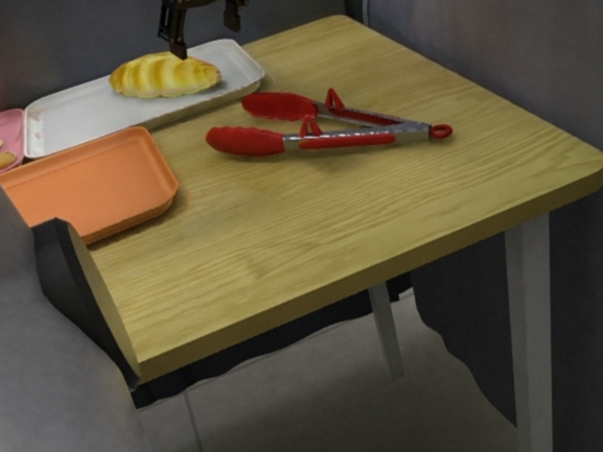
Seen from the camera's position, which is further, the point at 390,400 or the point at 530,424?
the point at 390,400

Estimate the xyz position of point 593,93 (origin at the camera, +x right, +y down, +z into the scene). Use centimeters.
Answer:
(25.2, -11.5, 56.4)

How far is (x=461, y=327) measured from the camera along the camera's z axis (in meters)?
1.112

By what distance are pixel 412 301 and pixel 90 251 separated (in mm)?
1057

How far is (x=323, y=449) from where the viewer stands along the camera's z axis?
4.135 feet

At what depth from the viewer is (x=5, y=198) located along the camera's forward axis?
32.1 cm

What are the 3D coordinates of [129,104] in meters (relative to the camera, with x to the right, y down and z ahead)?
(-0.226, -0.159, 0.885)

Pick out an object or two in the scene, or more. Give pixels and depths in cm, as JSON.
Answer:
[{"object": "white tray", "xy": [70, 122], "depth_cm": 88.0}, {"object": "golden croissant", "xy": [186, 73], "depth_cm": 85.3}]

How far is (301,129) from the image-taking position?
643 millimetres

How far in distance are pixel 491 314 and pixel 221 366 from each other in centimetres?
57.1

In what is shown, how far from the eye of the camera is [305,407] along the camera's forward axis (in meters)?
1.357

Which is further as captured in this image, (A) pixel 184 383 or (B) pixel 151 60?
(A) pixel 184 383

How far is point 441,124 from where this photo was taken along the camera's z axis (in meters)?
0.625

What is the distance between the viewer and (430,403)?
1289 mm

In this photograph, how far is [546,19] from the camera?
0.590 metres

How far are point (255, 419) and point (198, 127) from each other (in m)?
0.781

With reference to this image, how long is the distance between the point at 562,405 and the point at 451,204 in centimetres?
44.8

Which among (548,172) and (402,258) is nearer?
(402,258)
